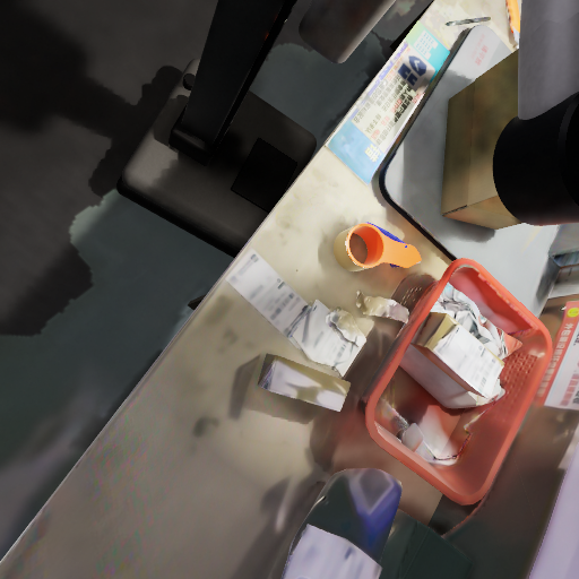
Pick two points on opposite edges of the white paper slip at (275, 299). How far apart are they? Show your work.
Physical size ≈ 7.1 cm
Edges: (262, 314), (289, 286)
Size in pixels = √((289 - 262)² + (314 - 286)²) = 39 px
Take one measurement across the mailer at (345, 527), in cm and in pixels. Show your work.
Physical size ≈ 12.8 cm
Edges: (306, 517), (387, 538)
Size in pixels = √((387 - 306)² + (538 - 517)²) = 84 px
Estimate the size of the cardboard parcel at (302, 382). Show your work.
Physical size ≈ 15.0 cm
Edges: (261, 369), (345, 397)
Size in pixels = √((345 - 261)² + (397 - 369)²) = 89 px
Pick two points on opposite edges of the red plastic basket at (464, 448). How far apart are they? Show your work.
Physical size ≈ 28.0 cm
Edges: (395, 338), (522, 417)
Size in pixels = √((522 - 395)² + (417 - 338)²) = 150 px
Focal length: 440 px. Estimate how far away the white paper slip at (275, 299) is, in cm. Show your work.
Distance = focal length × physical size / size in pixels = 440 × 7.1 / 39 = 80.1 cm
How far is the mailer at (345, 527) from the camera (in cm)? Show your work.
Distance = focal length × physical size / size in pixels = 440 × 12.8 / 84 = 67.0 cm
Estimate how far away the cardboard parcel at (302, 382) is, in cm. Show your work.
Distance = focal length × physical size / size in pixels = 440 × 15.0 / 89 = 74.2 cm
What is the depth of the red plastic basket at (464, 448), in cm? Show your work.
Distance = focal length × physical size / size in pixels = 440 × 28.0 / 150 = 82.1 cm
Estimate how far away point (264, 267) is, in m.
0.784
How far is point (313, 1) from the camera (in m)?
0.656
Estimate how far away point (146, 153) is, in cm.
126.6
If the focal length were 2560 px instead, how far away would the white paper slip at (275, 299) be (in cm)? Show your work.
Distance = focal length × physical size / size in pixels = 2560 × 7.1 / 39 = 466.1 cm
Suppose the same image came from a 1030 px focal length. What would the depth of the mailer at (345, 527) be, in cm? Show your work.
Distance = focal length × physical size / size in pixels = 1030 × 12.8 / 84 = 157.0 cm
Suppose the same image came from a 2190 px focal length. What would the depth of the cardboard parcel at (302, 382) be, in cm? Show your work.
Distance = focal length × physical size / size in pixels = 2190 × 15.0 / 89 = 369.1 cm
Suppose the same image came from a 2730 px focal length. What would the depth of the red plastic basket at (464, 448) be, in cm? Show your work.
Distance = focal length × physical size / size in pixels = 2730 × 28.0 / 150 = 509.6 cm
